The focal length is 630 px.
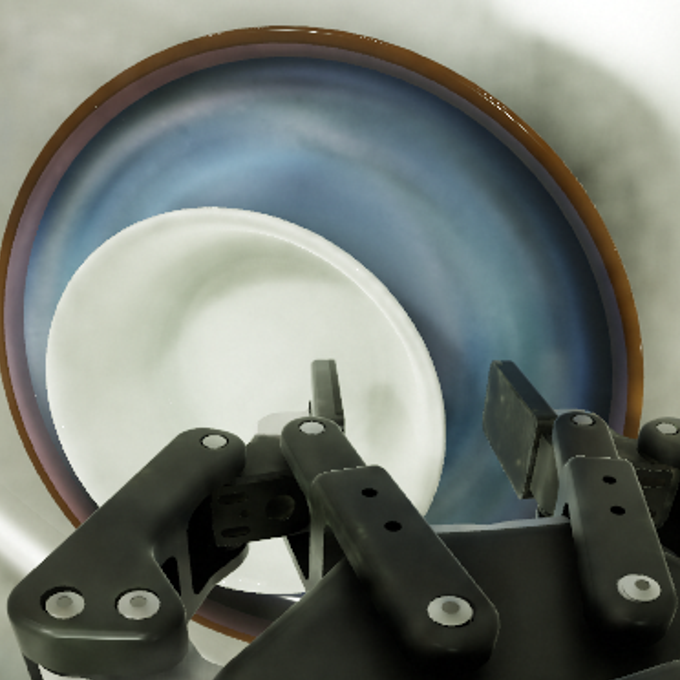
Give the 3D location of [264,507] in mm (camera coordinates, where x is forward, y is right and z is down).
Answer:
(118, -14, 32)

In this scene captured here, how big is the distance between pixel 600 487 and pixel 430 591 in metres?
0.038

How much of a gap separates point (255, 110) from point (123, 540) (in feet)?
0.454

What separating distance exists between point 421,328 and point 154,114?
108 millimetres

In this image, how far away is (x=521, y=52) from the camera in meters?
0.172

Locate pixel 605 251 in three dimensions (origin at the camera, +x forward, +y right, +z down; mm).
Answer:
(156, 70, -22)

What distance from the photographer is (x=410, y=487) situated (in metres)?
0.169

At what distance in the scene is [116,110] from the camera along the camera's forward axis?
0.584 ft

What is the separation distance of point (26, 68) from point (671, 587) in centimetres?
24.8

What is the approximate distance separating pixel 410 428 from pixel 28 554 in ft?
0.662

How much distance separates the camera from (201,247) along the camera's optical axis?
0.190 m

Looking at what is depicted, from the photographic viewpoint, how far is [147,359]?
211 millimetres

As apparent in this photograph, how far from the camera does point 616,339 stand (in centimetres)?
16.8

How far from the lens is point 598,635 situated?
0.234ft

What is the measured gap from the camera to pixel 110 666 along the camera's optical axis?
0.071 meters

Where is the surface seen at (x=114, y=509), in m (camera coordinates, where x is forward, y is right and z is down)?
(0.093, -0.035, 0.027)

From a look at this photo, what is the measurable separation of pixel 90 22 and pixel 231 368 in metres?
0.133

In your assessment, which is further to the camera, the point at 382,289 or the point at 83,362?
the point at 83,362

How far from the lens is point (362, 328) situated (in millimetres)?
198
